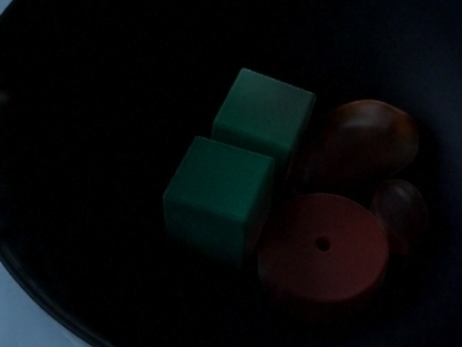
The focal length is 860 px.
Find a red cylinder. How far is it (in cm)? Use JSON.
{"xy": [299, 267], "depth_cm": 24.3}
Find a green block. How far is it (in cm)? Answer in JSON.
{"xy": [198, 194], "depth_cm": 24.1}
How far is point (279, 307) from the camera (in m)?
0.247
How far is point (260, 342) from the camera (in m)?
0.243
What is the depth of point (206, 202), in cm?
23.9
